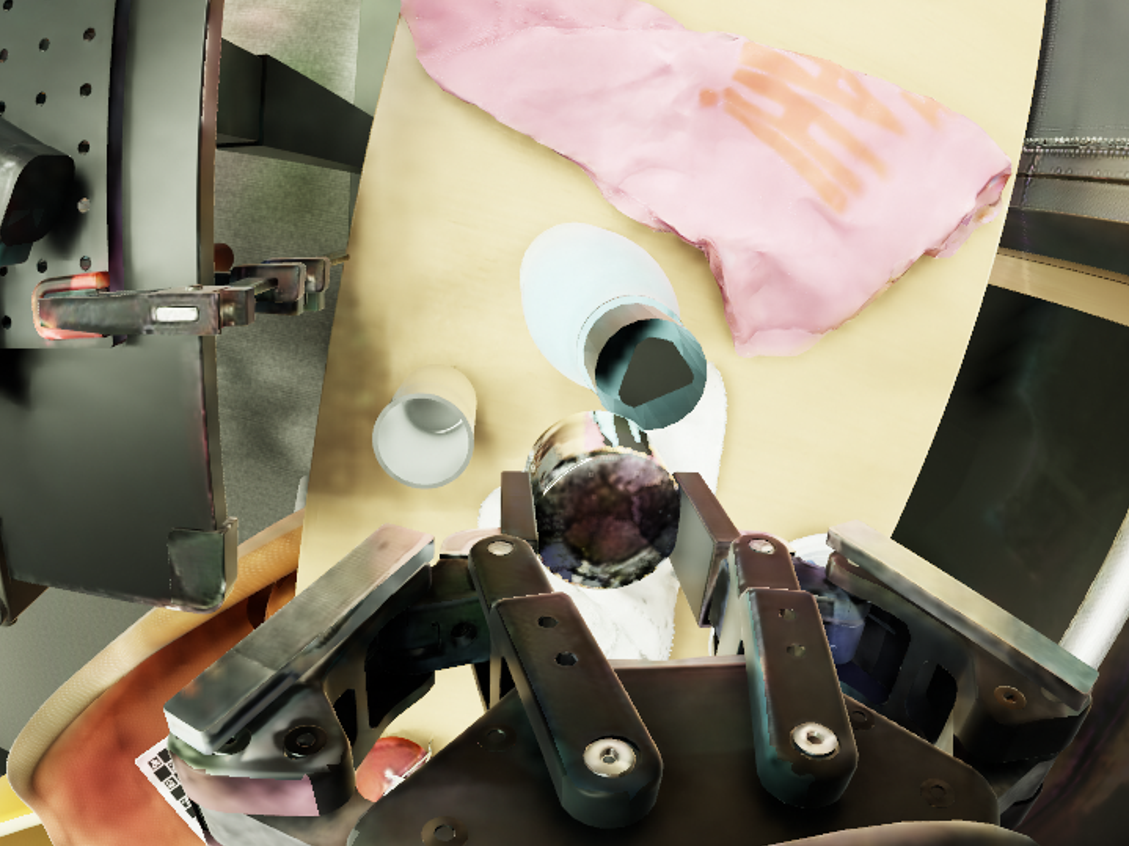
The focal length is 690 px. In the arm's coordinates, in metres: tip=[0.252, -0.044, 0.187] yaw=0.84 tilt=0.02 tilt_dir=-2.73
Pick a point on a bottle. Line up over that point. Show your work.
Bottle: at (589, 325)
Spot straight below the gripper: (563, 373)
Error right in the image ≈ 0.002 m
Error up in the image ≈ 0.035 m
Image right, in the arm's axes = (cos(yaw), sin(yaw)) = (cos(0.84), sin(0.84)) = (0.667, 0.745)
Image up, in the arm's axes = (-sin(yaw), cos(yaw)) = (-0.745, 0.667)
Move = error right × image right + error up × image up = 0.002 × (0.667, 0.745) + 0.035 × (-0.745, 0.667) = (-0.025, 0.025) m
Goal = tip + move = (0.252, -0.044) + (-0.025, 0.025) = (0.227, -0.019) m
Length of the move = √((-0.025)² + 0.025²) = 0.035 m
Lined up to begin with (within 0.02 m)? 0.035 ≥ 0.02, so no
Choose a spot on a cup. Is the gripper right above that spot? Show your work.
Cup: at (438, 427)
Spot straight below the gripper: (563, 373)
Error right in the image ≈ -0.071 m
Error up in the image ≈ -0.078 m
Image right, in the arm's axes = (cos(yaw), sin(yaw)) = (cos(0.84), sin(0.84)) = (0.667, 0.745)
Image up, in the arm's axes = (-sin(yaw), cos(yaw)) = (-0.745, 0.667)
Move = error right × image right + error up × image up = -0.071 × (0.667, 0.745) + (-0.078) × (-0.745, 0.667) = (0.011, -0.105) m
Goal = tip + move = (0.252, -0.044) + (0.011, -0.105) = (0.263, -0.149) m
Length of the move = √(0.011² + (-0.105)²) = 0.106 m
Lined up (within 0.02 m)? 0.106 ≥ 0.02, so no
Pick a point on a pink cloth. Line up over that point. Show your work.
Pink cloth: at (778, 153)
Spot straight below the gripper: (563, 373)
Error right in the image ≈ 0.136 m
Error up in the image ≈ 0.115 m
Image right, in the arm's axes = (cos(yaw), sin(yaw)) = (cos(0.84), sin(0.84)) = (0.667, 0.745)
Image up, in the arm's axes = (-sin(yaw), cos(yaw)) = (-0.745, 0.667)
Move = error right × image right + error up × image up = 0.136 × (0.667, 0.745) + 0.115 × (-0.745, 0.667) = (0.005, 0.178) m
Goal = tip + move = (0.252, -0.044) + (0.005, 0.178) = (0.257, 0.134) m
Length of the move = √(0.005² + 0.178²) = 0.178 m
Lined up to begin with (within 0.02 m)? 0.178 ≥ 0.02, so no
